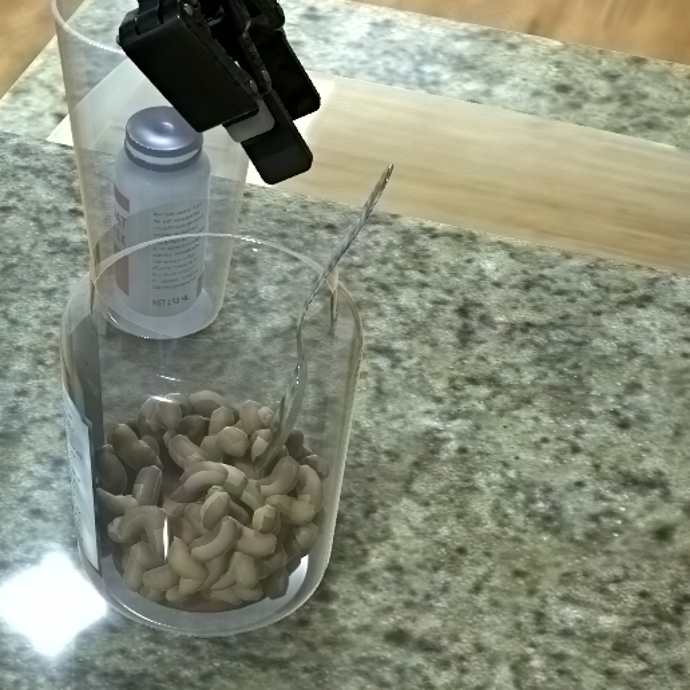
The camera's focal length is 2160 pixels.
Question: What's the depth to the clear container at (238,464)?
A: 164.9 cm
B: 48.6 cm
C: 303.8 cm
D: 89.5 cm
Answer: D: 89.5 cm

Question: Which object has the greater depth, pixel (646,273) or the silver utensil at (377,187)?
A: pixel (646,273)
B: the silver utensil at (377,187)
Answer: A: pixel (646,273)

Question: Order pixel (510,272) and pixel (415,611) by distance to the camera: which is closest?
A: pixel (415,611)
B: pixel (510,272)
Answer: A: pixel (415,611)

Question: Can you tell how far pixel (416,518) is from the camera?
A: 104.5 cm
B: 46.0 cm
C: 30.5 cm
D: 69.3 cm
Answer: A: 104.5 cm

